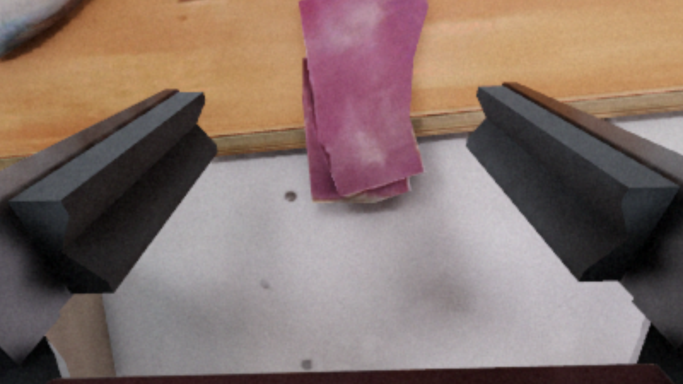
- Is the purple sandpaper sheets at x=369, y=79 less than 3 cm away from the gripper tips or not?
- No.
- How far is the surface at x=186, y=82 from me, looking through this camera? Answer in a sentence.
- From where the picture was taken, the surface at x=186, y=82 is about 16.3 cm away.
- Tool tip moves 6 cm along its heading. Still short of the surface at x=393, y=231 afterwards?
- No.
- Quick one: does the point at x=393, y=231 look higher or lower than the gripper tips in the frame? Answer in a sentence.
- The point at x=393, y=231 is lower in the frame.
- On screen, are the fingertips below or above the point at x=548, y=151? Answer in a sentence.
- The fingertips appear above the point at x=548, y=151 in the photo.
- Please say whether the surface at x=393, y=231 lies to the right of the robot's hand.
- Yes.
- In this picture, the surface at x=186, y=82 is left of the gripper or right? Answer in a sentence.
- Aligning the TCP with the surface at x=186, y=82 requires a shift to the left.
